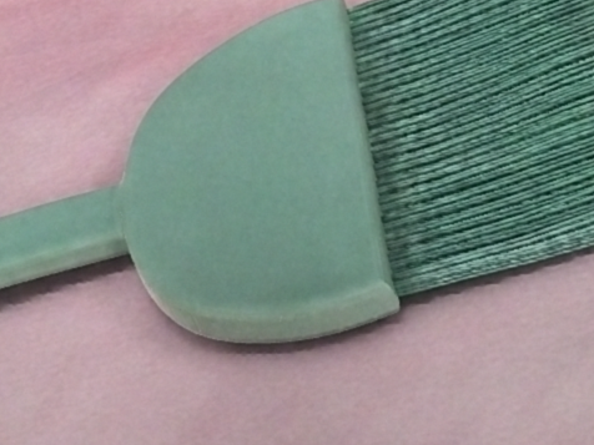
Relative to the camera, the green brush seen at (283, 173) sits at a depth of 72 cm.
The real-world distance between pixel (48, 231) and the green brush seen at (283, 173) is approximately 5 cm.
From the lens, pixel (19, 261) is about 73 cm away.
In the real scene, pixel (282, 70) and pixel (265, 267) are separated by 7 cm, point to point.
